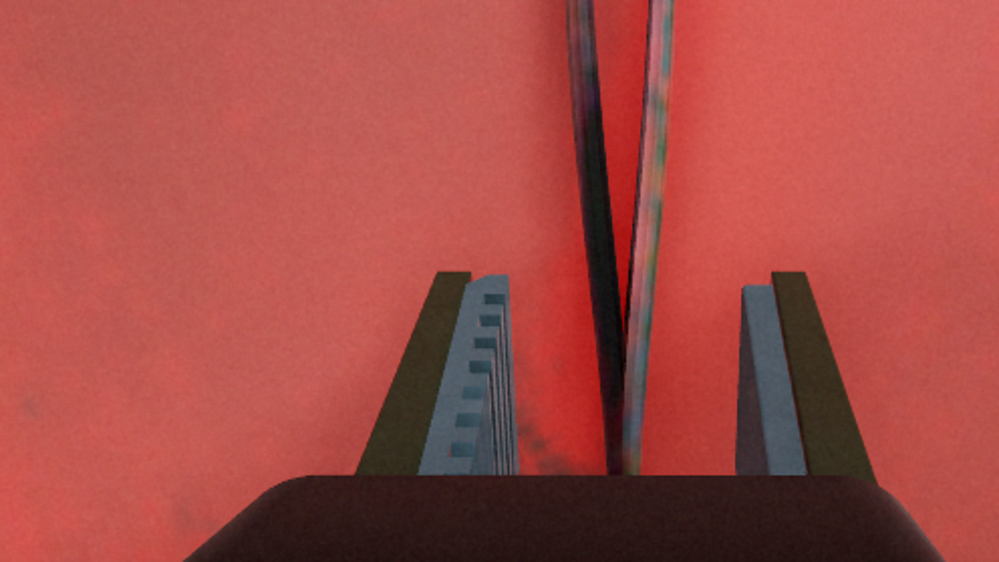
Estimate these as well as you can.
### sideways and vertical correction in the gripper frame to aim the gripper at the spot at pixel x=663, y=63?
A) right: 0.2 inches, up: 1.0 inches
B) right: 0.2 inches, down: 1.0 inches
A

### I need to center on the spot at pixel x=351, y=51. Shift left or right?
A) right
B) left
B

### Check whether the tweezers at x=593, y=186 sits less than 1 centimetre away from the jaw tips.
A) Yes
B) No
B

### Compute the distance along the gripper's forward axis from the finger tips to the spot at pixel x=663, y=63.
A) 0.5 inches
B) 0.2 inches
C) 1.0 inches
C

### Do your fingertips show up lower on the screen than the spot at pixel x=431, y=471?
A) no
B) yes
A

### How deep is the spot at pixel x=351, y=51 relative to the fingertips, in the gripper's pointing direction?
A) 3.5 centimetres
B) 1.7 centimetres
A

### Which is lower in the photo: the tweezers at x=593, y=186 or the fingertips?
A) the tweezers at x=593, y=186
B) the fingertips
B

